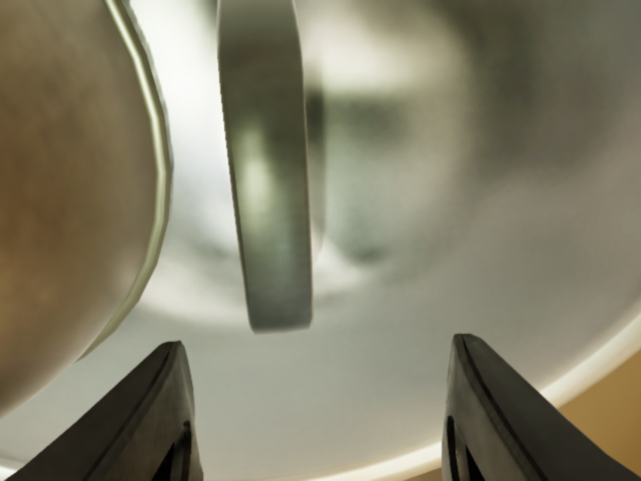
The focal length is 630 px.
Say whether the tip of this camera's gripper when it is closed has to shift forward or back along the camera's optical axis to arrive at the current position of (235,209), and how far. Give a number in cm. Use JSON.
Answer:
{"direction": "forward", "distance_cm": 4.9}

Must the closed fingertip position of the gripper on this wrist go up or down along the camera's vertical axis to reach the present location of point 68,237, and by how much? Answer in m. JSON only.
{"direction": "up", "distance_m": 0.021}

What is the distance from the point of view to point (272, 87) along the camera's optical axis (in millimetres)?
133

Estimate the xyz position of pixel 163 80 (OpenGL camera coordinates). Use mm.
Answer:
(-41, 42, -165)

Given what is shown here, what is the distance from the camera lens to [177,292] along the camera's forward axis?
0.672 feet

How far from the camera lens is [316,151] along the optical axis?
0.594 ft

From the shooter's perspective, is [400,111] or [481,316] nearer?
[400,111]

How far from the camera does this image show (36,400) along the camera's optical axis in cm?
23.2

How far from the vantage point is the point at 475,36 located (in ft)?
0.552

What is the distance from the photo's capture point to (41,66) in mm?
130

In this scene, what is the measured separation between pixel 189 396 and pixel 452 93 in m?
0.116

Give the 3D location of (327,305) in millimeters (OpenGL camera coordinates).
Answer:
(2, -22, -215)

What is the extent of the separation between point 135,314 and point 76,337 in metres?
0.041

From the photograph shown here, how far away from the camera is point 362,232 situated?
7.83 inches

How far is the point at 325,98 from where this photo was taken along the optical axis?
0.172 metres

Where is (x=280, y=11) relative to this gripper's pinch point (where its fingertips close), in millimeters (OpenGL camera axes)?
(-8, 71, -40)

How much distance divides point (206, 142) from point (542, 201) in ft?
0.355

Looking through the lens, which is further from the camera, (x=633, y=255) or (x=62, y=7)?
(x=633, y=255)

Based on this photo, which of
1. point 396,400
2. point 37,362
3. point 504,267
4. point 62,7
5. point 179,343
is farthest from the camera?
point 396,400

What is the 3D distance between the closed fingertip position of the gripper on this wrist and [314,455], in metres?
0.188

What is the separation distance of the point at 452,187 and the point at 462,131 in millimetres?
19

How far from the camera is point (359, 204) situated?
0.193m

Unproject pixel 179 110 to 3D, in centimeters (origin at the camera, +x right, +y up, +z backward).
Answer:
(-3.8, 3.5, -17.0)

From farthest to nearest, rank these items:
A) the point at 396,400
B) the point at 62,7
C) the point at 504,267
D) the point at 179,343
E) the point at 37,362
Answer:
the point at 396,400, the point at 504,267, the point at 37,362, the point at 62,7, the point at 179,343

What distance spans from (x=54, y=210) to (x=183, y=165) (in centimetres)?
4.8

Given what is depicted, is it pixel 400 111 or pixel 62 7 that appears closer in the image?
pixel 62 7

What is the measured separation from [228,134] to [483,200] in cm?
9.5
